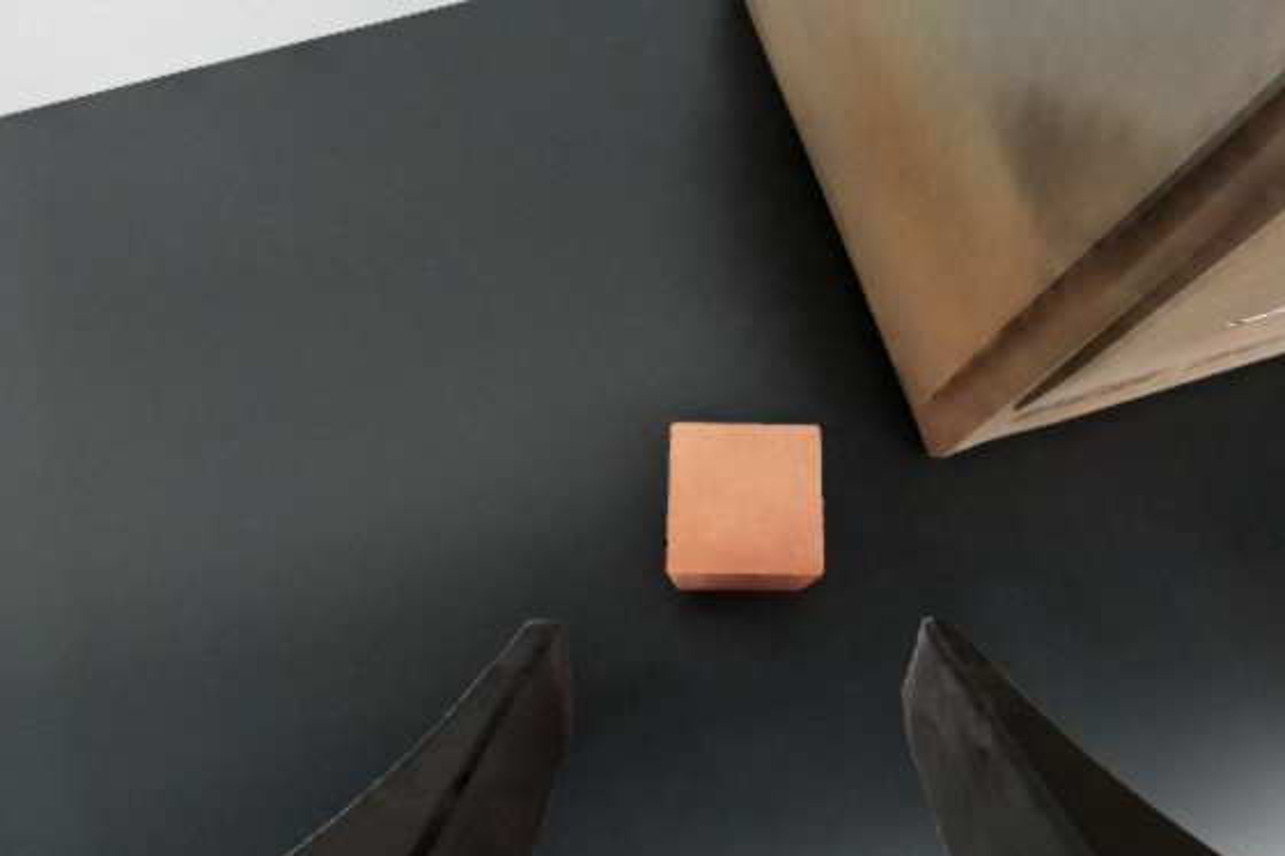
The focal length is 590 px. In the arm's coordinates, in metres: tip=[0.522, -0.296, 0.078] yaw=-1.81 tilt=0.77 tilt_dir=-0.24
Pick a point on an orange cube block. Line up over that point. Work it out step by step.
Orange cube block: at (744, 542)
Going straight down, the gripper lands at: (730, 650)
Gap right in the image ≈ 0.003 m
Gap up in the image ≈ 0.023 m
Image right, in the arm's axes = (cos(yaw), sin(yaw)) = (cos(-1.81), sin(-1.81)) = (-0.237, -0.972)
Image up, in the arm's axes = (-sin(yaw), cos(yaw)) = (0.972, -0.237)
Move = gap right × image right + gap up × image up = 0.003 × (-0.237, -0.972) + 0.023 × (0.972, -0.237) = (0.022, -0.008) m
New position = tip + move = (0.522, -0.296) + (0.022, -0.008) = (0.544, -0.304) m
Distance to move = √(0.022² + (-0.008)²) = 0.023 m
Lined up to begin with (within 0.02 m)? 0.023 ≥ 0.02, so no
